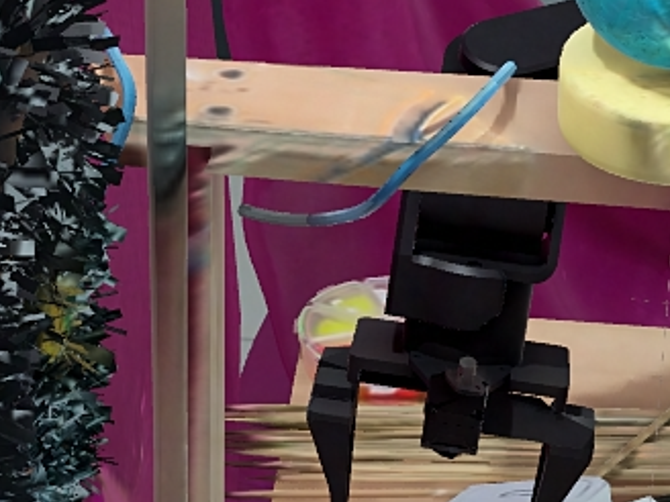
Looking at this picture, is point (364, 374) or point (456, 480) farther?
point (456, 480)

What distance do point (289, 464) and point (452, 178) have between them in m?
0.442

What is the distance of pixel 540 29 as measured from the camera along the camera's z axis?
1289 millimetres

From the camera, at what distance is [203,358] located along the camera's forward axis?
113.0cm

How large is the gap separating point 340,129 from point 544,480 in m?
0.266

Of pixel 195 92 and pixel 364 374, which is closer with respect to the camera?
pixel 195 92

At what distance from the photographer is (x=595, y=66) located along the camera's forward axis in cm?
106.7

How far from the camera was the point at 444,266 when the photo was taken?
1242 millimetres

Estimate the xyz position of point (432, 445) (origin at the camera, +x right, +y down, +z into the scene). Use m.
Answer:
(0.042, 0.085, 1.195)

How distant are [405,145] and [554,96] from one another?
7.2 cm

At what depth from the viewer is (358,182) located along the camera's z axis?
1.076 metres

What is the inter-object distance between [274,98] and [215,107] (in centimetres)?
2.4

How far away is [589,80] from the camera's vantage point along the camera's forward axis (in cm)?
105.7

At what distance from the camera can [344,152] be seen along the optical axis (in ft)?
3.510

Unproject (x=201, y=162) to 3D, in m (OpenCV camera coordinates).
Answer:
(-0.052, -0.035, 1.081)

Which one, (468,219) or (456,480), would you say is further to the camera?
(456,480)

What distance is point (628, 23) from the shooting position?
1.035 meters
